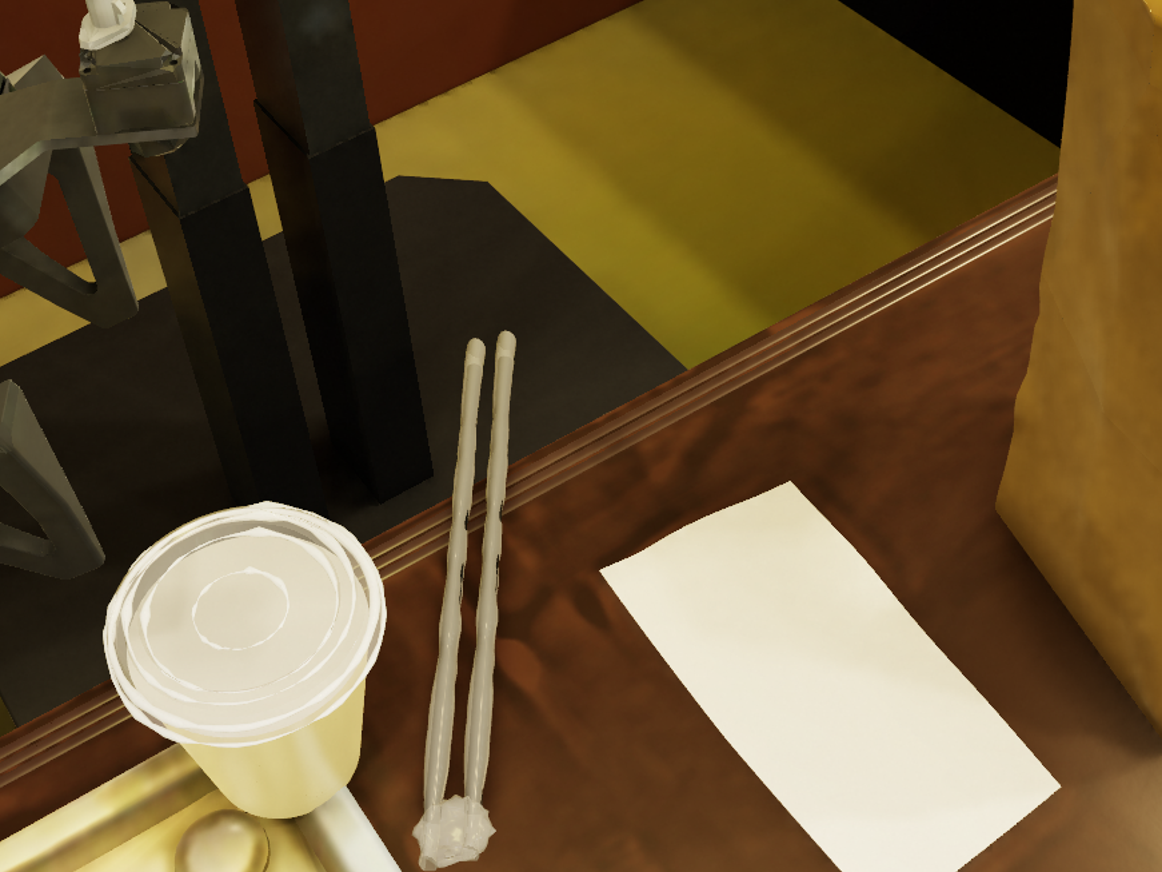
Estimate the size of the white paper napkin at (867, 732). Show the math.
Real span ≈ 15.6 cm
Endpoints: (687, 524), (974, 857)
Span in the image = sqrt((974 - 687)^2 + (857 - 524)^2) = 440 px
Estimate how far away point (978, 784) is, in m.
0.560
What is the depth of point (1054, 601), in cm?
60.6
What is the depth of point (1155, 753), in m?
0.562
